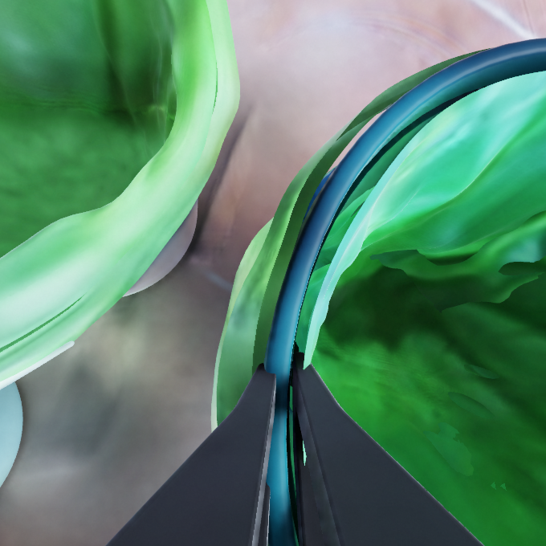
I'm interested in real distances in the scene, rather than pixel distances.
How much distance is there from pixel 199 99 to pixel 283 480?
133mm

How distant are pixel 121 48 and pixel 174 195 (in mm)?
177

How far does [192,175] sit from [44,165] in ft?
1.06

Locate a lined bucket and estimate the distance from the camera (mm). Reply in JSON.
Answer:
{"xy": [466, 283], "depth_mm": 320}

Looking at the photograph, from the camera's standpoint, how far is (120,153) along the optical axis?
15.41 inches

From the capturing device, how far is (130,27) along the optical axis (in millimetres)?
227

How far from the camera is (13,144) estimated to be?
0.36 m

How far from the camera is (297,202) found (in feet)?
0.35

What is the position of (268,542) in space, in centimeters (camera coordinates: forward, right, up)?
(9.5, -0.1, -6.2)

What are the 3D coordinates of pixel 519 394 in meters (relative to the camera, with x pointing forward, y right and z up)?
(0.273, 0.183, -0.087)

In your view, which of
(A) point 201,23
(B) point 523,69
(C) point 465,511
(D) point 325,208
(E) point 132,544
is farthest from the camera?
(C) point 465,511

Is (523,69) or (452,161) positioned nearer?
(523,69)

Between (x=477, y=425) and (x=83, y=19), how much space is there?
0.41m

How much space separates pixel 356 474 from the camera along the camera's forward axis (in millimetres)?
59

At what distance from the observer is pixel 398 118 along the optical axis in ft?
0.34

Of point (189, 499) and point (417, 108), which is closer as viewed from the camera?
point (189, 499)

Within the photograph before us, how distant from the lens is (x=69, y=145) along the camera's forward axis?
0.39 meters

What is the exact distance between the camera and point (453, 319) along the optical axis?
35.4 cm
